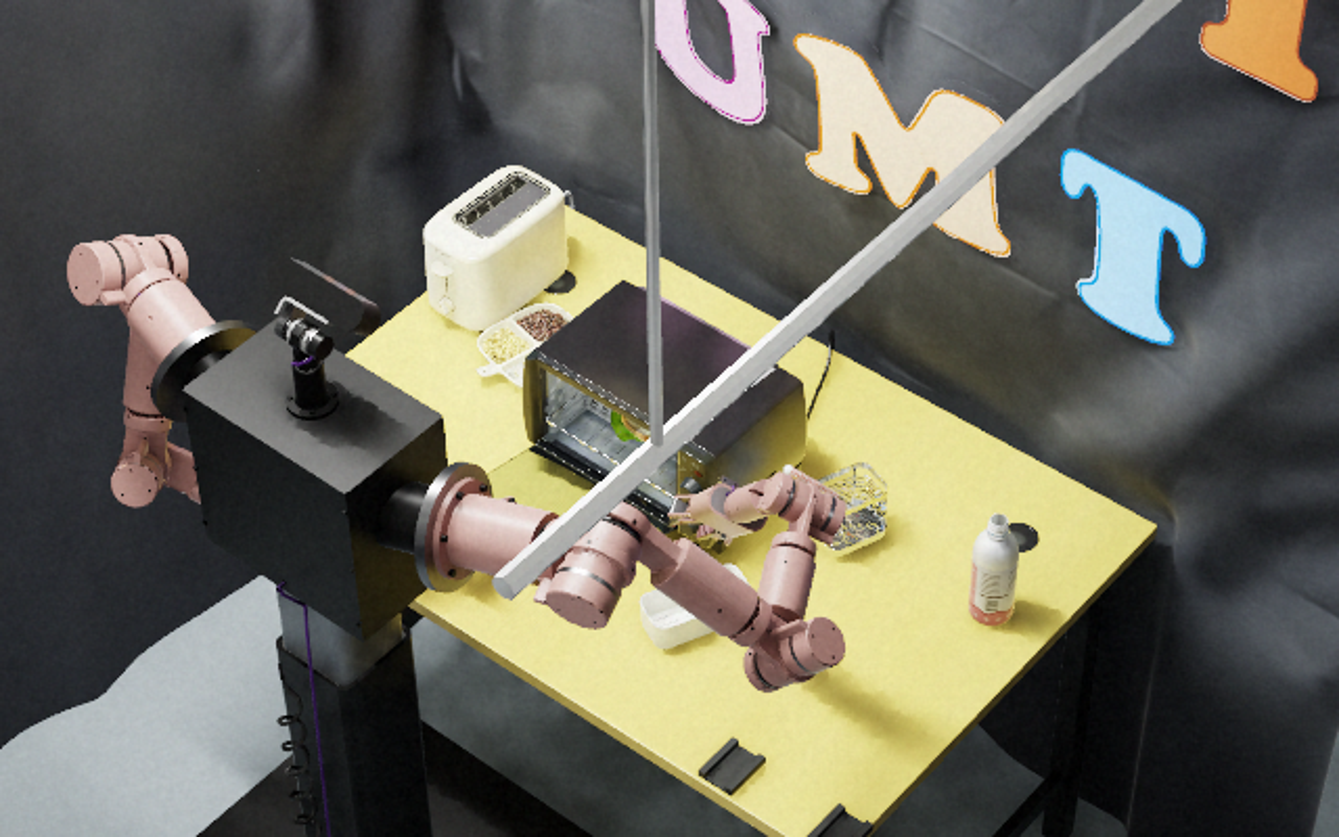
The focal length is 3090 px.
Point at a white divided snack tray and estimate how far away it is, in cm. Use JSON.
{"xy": [519, 331], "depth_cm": 486.6}
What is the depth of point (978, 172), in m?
2.522
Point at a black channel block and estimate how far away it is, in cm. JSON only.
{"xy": [720, 768], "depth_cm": 425.9}
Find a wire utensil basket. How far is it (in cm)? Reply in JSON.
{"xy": [848, 534], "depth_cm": 451.0}
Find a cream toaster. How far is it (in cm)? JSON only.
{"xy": [478, 260], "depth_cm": 477.2}
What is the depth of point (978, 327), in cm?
463.1
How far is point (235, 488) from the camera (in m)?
3.974
